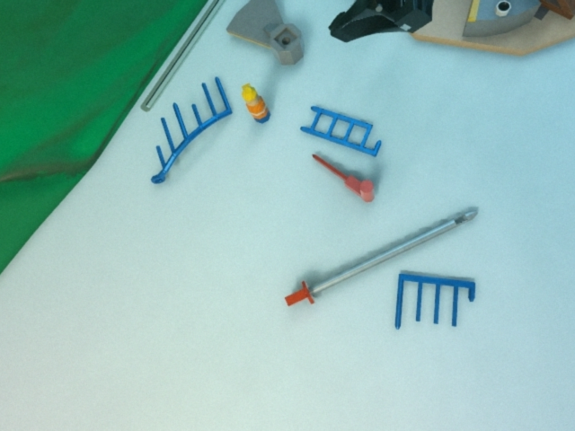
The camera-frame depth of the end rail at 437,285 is 39.1 centimeters.
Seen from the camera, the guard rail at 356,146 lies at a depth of 43.9 centimeters.
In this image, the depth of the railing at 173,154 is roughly 45.8 centimeters.
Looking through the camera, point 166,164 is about 46.3 centimeters away.
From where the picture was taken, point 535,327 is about 37.0 centimeters away.
